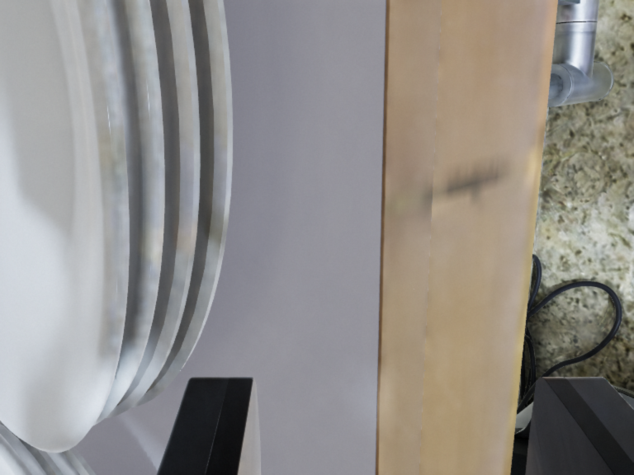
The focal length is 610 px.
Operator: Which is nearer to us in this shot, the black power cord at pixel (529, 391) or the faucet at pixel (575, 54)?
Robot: faucet
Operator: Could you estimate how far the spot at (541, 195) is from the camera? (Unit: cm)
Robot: 78.6
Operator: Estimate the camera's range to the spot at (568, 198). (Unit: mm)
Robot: 761
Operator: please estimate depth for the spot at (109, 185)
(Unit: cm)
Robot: 10.5
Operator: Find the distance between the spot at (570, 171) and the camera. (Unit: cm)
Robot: 75.2
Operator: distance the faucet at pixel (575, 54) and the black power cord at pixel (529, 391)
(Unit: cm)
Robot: 44.8
